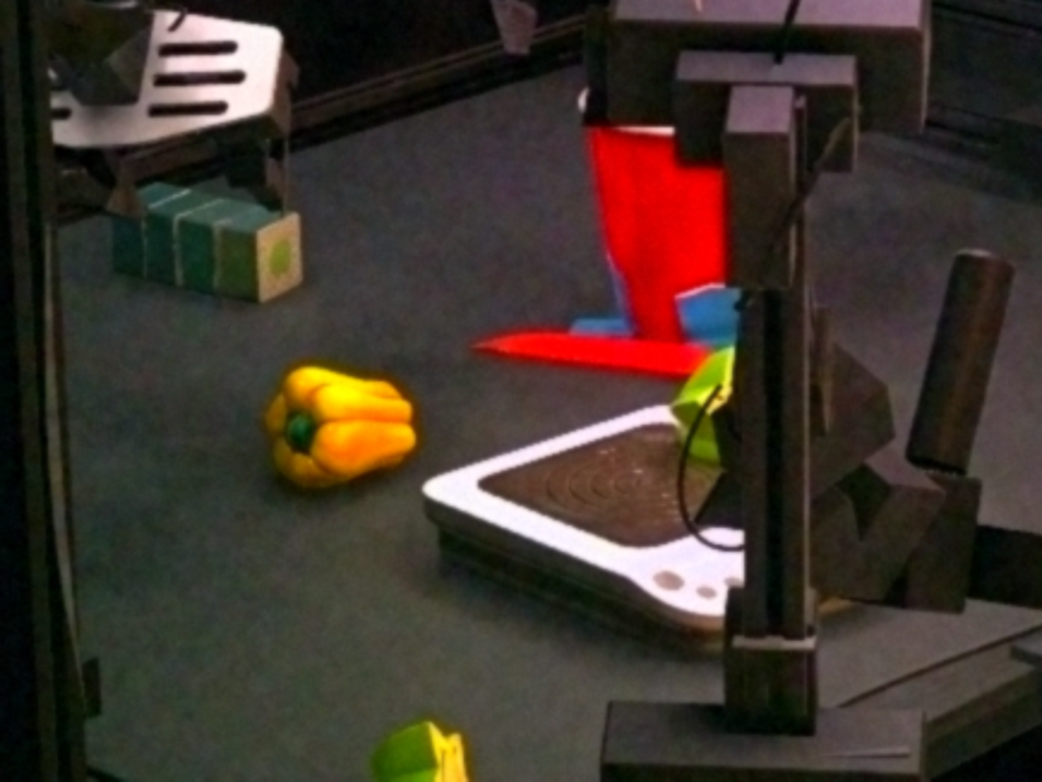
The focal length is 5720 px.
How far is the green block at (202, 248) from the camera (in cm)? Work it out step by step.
True size ≈ 4.9 cm
Edge pixels: (187, 290), (222, 199)
Apparent size = √((222 - 187)² + (290 - 199)²) = 97 px
Distance = focal length × true size / apparent size = 5720 × 4.9 / 97 = 288.9 cm
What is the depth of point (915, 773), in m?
1.854
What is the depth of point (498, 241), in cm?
284.4
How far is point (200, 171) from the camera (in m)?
2.939
